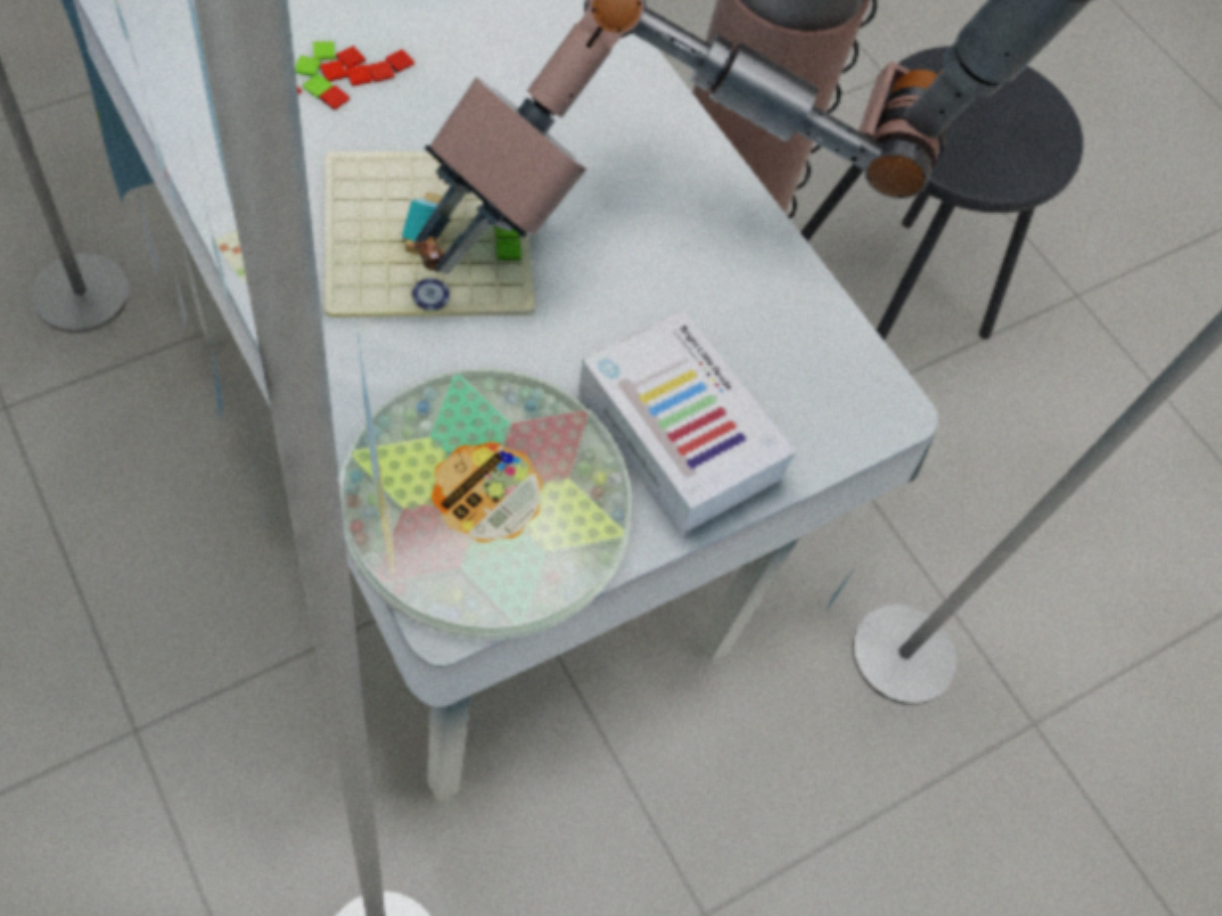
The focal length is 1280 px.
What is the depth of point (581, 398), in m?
1.310
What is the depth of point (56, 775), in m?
1.810
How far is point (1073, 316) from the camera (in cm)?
234.8
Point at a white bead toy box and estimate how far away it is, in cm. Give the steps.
Pixel: (630, 390)
Endpoints: (627, 337), (742, 500)
Size in the image = √((742 − 627)² + (500 − 337)²) = 199 px
Real size ≈ 19.6 cm
Distance from the camera = focal length × real size ÷ size in the image = 1280 × 19.6 ÷ 199 = 126.1 cm
